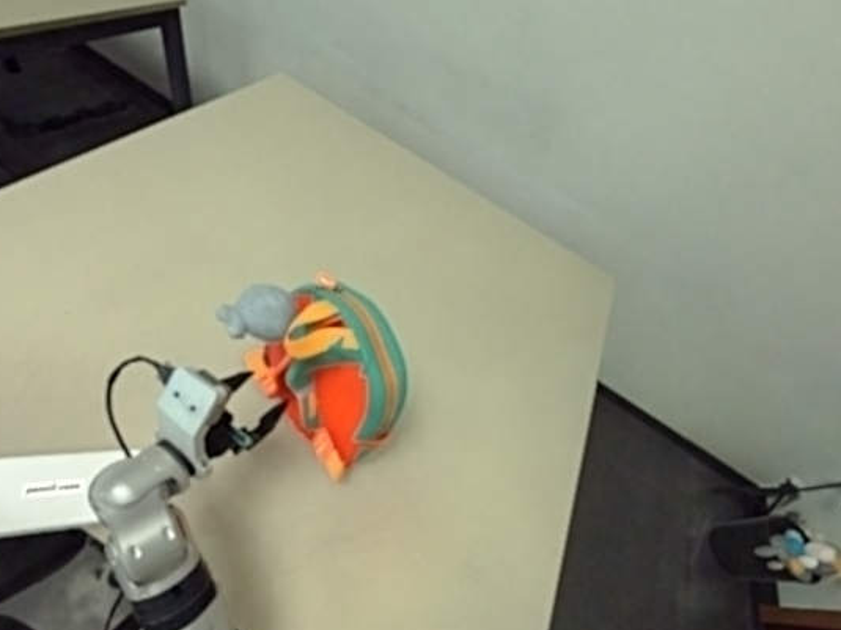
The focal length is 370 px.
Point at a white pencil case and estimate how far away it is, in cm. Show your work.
Position in the image: (3, 501)
Edges: (27, 457), (32, 532)
Size in pixels = √((32 − 27)² + (532 − 457)²) = 75 px
True size ≈ 9.2 cm
Depth = focal length × true size / size in pixels = 370 × 9.2 / 75 = 45.4 cm
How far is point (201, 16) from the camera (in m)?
1.566
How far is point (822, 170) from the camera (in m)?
1.007
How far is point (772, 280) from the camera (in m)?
1.233
